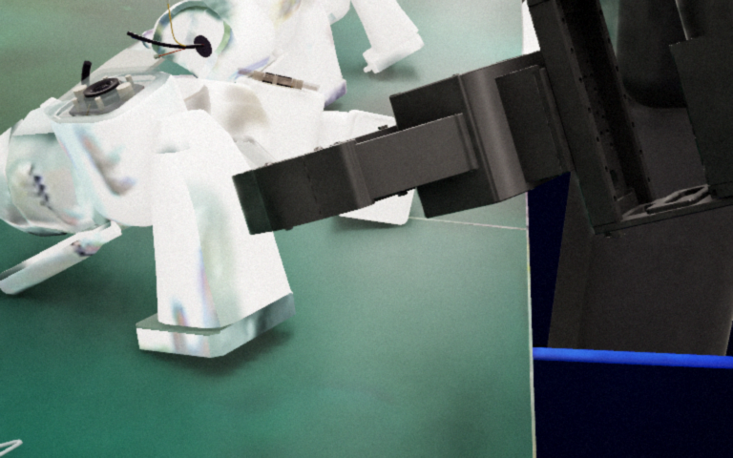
- Which of the spot at (240,121) and the spot at (441,373) is at the front, depth-wise?
= spot at (441,373)
- How far is the spot at (588,39) from where the picture was taken, in m?
= 0.486
- Give the depth of the spot at (537,453) relative to the camera. Answer in m.
= 0.820
